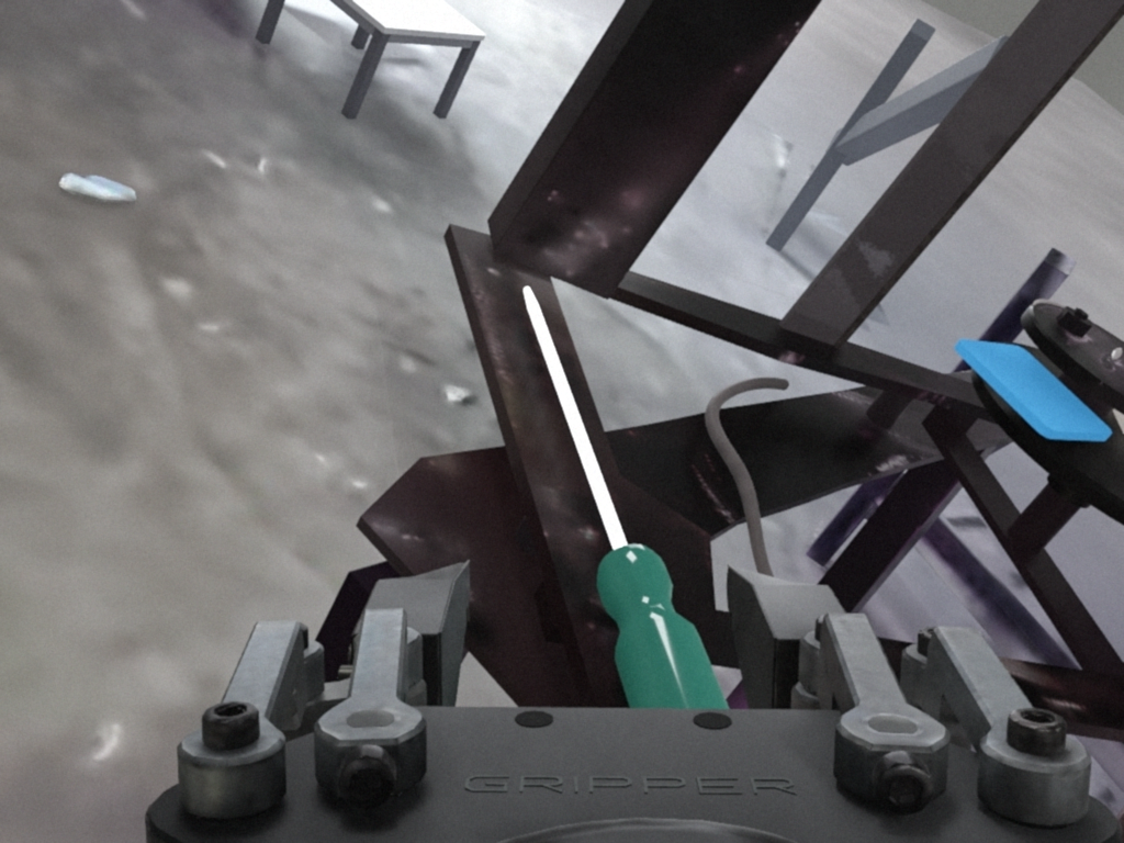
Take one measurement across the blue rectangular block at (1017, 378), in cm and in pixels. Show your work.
Actual span ≈ 5.7 cm
Edge pixels: (977, 340), (1084, 440)
Span in pixels = sqrt((1084 - 977)^2 + (440 - 340)^2) = 146 px
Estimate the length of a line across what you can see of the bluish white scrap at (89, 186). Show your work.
Actual span ≈ 8.4 cm
Edge pixels: (60, 181), (136, 196)
Span in pixels = sqrt((136 - 60)^2 + (196 - 181)^2) = 77 px
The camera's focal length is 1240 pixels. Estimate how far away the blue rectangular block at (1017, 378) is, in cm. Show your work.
Distance = focal length * actual span / span in pixels = 1240 * 5.7 / 146 = 48.4 cm
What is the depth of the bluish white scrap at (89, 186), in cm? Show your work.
Distance = focal length * actual span / span in pixels = 1240 * 8.4 / 77 = 135.3 cm
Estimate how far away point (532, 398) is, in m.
0.40
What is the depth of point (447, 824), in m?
0.12
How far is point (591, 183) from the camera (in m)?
0.45
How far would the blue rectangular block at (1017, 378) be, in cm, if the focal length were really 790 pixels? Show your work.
Distance = focal length * actual span / span in pixels = 790 * 5.7 / 146 = 30.8 cm
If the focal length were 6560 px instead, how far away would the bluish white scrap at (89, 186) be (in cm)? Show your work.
Distance = focal length * actual span / span in pixels = 6560 * 8.4 / 77 = 715.6 cm
